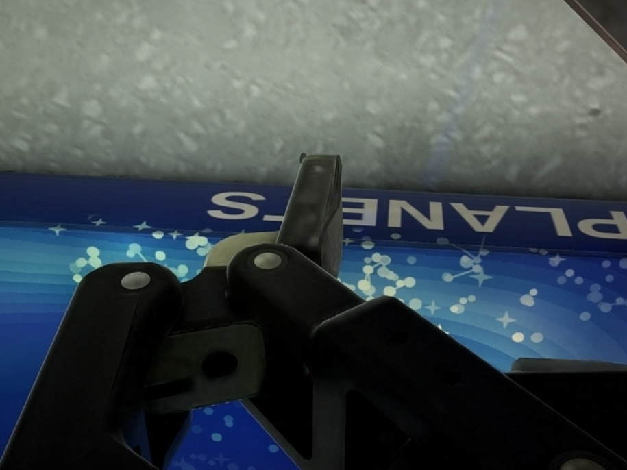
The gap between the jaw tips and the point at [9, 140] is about 14.8 centimeters.
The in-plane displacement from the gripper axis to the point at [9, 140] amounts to 14.0 centimeters to the left and 1.4 centimeters down.
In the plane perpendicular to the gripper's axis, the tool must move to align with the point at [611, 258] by 2.1 centimeters to the right and 2.4 centimeters down.
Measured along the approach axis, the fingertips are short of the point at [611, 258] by 0.7 centimeters.
